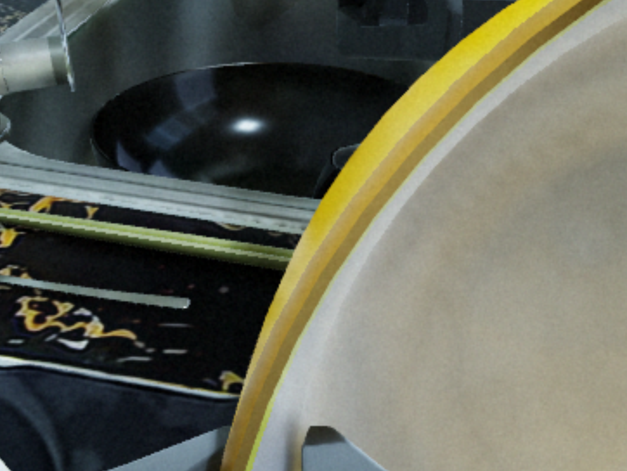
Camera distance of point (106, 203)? 20 inches.
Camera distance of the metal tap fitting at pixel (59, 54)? 21 inches.
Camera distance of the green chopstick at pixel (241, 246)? 18 inches.
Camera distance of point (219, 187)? 21 inches.
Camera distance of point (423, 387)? 6 inches.
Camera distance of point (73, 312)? 17 inches.
